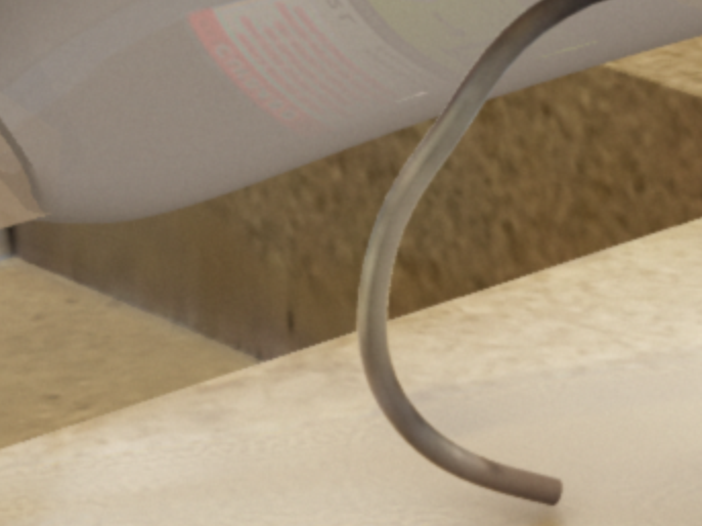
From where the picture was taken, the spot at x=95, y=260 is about 1.5m away.
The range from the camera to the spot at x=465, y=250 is 1.4m.
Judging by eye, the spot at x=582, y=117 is 1.3m from the camera.
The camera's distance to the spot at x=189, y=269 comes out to 1.5m.
